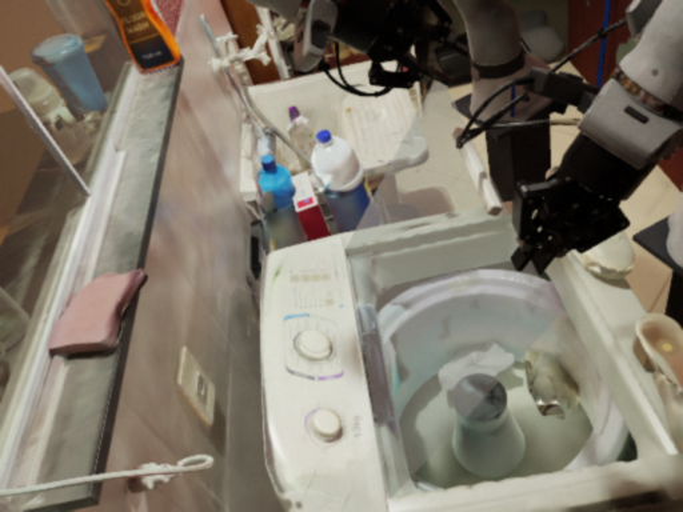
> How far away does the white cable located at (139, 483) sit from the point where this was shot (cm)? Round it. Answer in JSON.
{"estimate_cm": 66}
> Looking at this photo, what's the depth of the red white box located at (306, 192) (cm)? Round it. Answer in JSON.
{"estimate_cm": 133}
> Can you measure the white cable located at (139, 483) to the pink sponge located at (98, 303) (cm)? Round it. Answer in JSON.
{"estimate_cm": 21}
